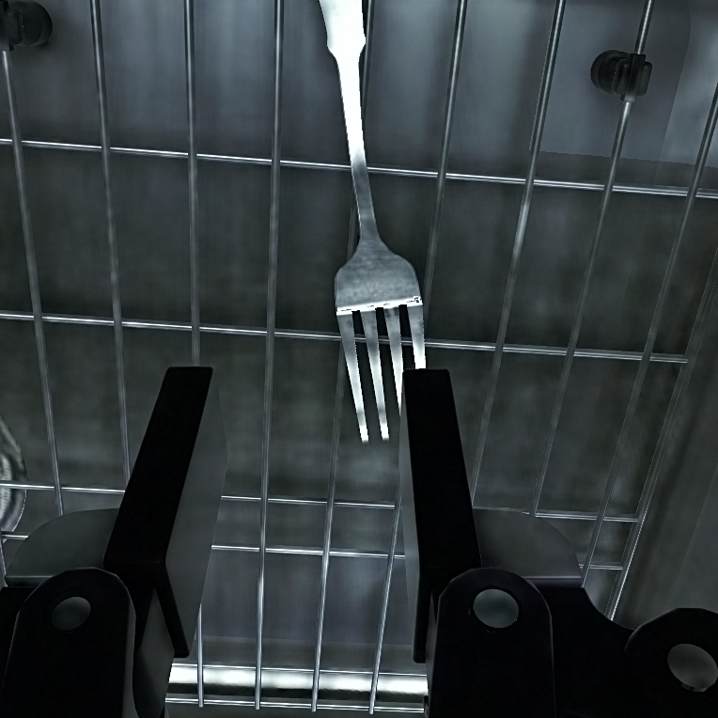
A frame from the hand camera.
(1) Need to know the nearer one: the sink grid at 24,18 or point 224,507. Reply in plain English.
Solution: Out of the sink grid at 24,18 and point 224,507, closest to the camera is the sink grid at 24,18.
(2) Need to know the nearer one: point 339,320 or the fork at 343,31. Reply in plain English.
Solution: Out of point 339,320 and the fork at 343,31, closest to the camera is the fork at 343,31.
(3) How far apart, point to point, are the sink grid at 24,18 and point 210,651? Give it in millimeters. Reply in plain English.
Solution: Taking depth into account, the sink grid at 24,18 and point 210,651 are 283mm apart.
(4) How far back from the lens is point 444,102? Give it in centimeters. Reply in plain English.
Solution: In camera coordinates, point 444,102 has a depth of 25.6cm.
